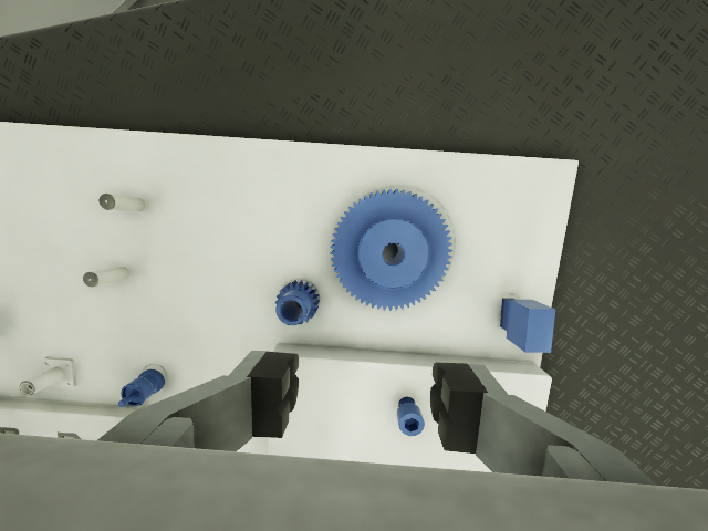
<question>Range to the small blue fastener seen at x=410, y=413, in mm? Tell me briefly.</question>
<answer>Somewhere near 128 millimeters.</answer>
<question>Range to point x=639, y=65, in mm? Tell me briefly.</question>
<answer>Somewhere near 135 millimeters.</answer>
<question>Range to point x=24, y=68, in mm? Tell me briefly.</question>
<answer>Somewhere near 140 millimeters.</answer>
<question>Range to point x=235, y=334, in mm? Tell me briefly.</question>
<answer>Somewhere near 154 millimeters.</answer>
<question>Range to point x=699, y=351, in mm? Tell me briefly.</question>
<answer>Somewhere near 157 millimeters.</answer>
<question>Range to point x=374, y=334, in mm? Tell me briefly.</question>
<answer>Somewhere near 152 millimeters.</answer>
<question>So how far away from us is point x=388, y=180 in this picture, in mm? Tell me briefly.</question>
<answer>Point x=388, y=180 sits about 139 millimeters away.</answer>
